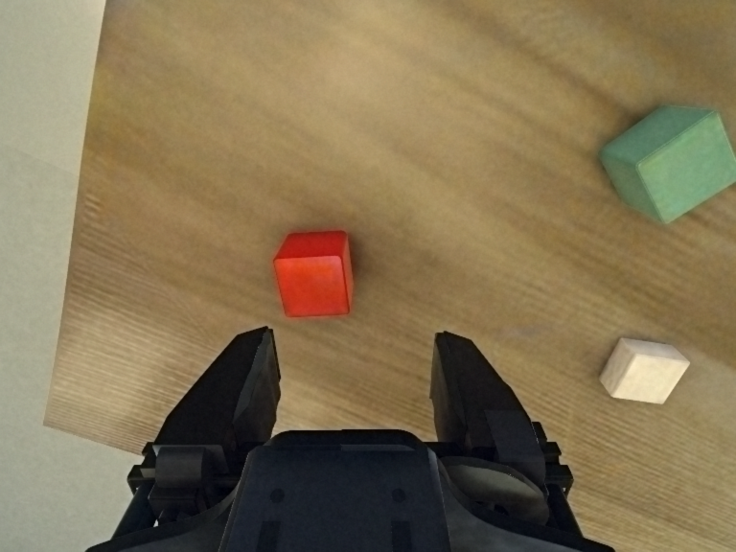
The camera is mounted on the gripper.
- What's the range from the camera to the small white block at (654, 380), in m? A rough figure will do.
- ~0.21 meters
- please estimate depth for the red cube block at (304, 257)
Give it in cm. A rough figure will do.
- ~17 centimeters
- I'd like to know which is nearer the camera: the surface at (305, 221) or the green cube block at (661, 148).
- the green cube block at (661, 148)
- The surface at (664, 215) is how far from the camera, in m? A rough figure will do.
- ~0.15 meters
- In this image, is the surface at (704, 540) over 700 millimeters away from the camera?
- no
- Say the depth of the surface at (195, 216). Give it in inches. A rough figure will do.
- ~7 inches
